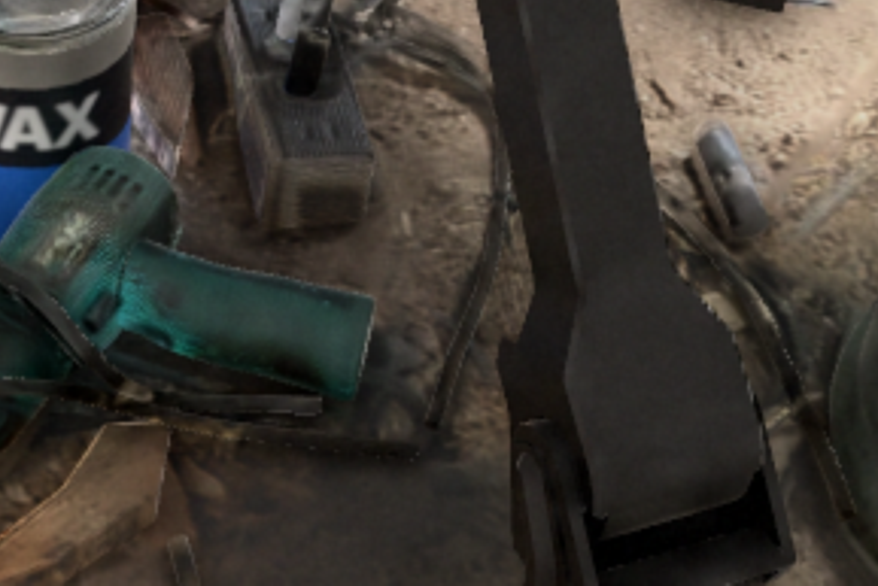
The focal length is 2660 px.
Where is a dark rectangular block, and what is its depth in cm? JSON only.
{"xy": [314, 174], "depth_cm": 117.1}
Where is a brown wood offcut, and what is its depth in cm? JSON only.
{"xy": [50, 545], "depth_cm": 102.5}
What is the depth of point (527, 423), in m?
0.926
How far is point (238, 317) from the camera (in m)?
1.090
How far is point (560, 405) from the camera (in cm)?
91.4
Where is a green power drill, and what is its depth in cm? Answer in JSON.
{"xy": [274, 332], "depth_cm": 109.0}
